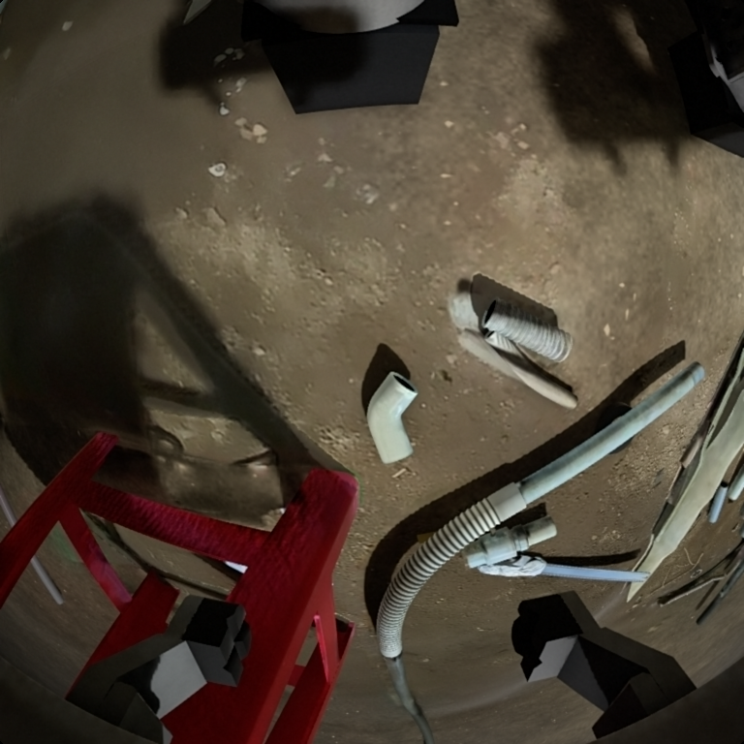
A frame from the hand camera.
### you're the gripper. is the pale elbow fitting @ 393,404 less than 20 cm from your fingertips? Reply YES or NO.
NO.

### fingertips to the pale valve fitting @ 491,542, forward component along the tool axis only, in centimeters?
29.9 cm along the approach axis.

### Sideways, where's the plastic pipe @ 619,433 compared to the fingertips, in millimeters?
It comes to 298 mm right.

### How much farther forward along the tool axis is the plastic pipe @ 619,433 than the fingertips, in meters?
Roughly 0.281 m.

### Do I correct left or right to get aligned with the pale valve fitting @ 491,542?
Right, as far as I can tell.

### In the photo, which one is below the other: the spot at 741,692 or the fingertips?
In the photo, the spot at 741,692 is below the fingertips.

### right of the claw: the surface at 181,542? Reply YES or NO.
NO.

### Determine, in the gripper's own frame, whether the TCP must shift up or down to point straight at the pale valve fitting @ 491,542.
It's down in the gripper's frame.

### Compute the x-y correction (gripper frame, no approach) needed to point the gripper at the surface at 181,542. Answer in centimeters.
It's 18.7 cm left and 13.3 cm down.

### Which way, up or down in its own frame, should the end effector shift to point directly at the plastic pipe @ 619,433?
Go down.

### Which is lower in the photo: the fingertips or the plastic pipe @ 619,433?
In the photo, the fingertips appear lower than the plastic pipe @ 619,433.

